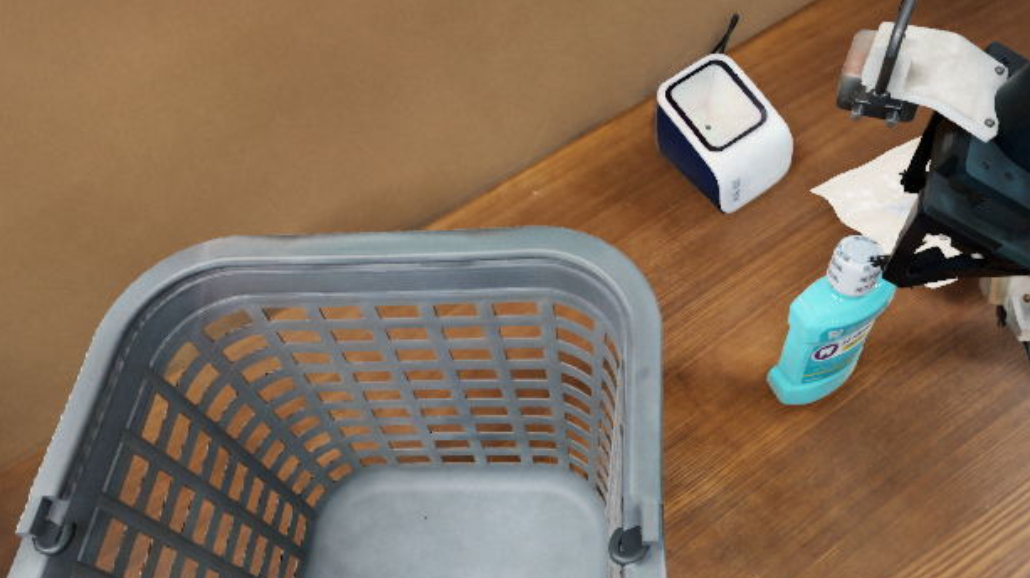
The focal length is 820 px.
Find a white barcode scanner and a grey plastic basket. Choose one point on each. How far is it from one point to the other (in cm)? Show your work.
White barcode scanner: pixel (740, 128), depth ≈ 77.9 cm
Grey plastic basket: pixel (394, 573), depth ≈ 61.3 cm
Difference across the image ≈ 47.8 cm
Depth difference = 77.9 − 61.3 = 16.6 cm
Total distance = √(difference across the image² + depth difference²) = √(47.8² + 16.6²) = 50.6 cm
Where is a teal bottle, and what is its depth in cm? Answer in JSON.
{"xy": [847, 320], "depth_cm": 56.2}
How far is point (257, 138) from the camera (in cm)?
64.2
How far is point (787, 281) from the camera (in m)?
0.737
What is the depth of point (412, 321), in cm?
48.8
